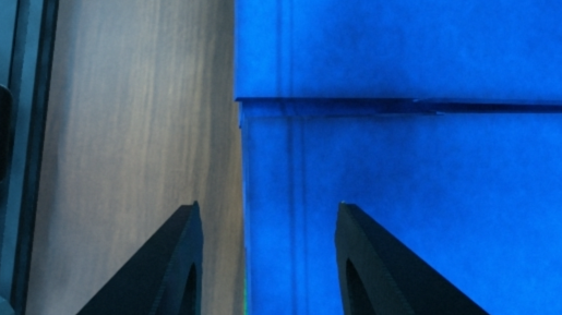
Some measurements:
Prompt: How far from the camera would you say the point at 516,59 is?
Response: around 5.4 in

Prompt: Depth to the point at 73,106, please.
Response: around 8.3 in

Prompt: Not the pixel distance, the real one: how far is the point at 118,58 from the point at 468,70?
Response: around 6.7 in

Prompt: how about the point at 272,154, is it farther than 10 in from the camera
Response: no

